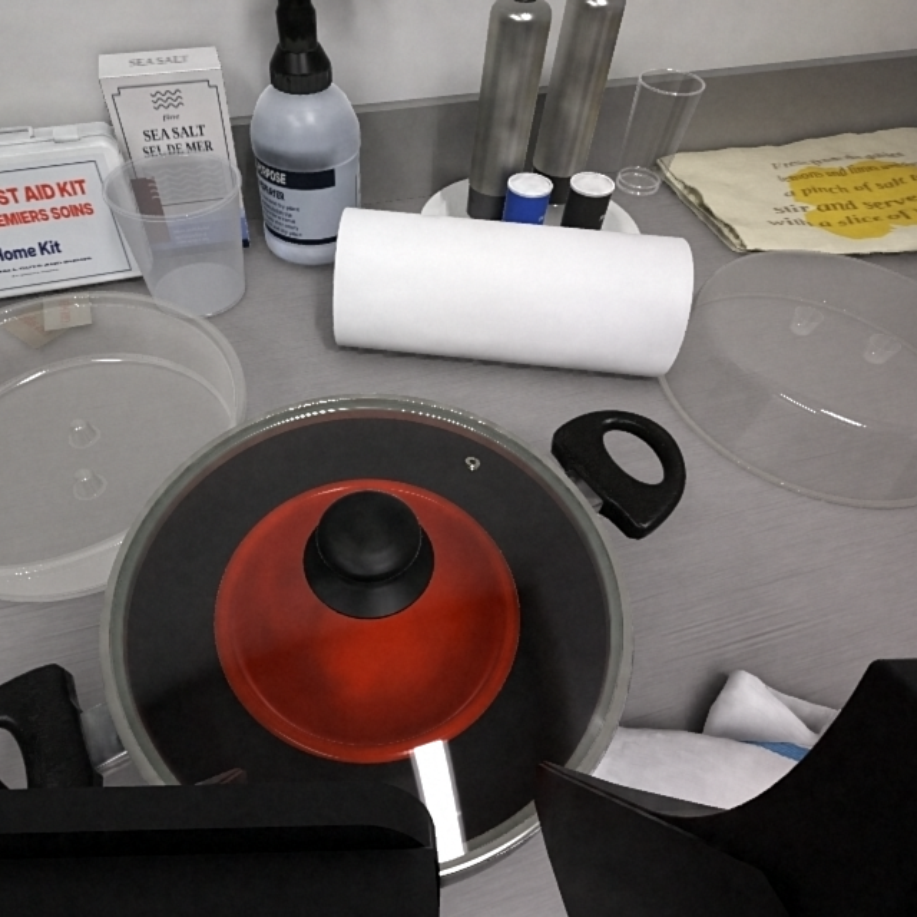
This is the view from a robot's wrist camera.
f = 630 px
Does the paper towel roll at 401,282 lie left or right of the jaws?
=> The paper towel roll at 401,282? right.
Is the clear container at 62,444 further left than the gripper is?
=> Yes
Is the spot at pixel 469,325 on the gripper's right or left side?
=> right
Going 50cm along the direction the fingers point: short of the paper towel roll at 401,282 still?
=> No
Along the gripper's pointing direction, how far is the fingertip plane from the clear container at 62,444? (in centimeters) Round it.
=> 35cm forward.
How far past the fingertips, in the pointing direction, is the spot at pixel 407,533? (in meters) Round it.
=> 0.12m ahead.
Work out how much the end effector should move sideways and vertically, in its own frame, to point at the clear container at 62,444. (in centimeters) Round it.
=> It's 24cm left and 5cm down in the gripper's frame.
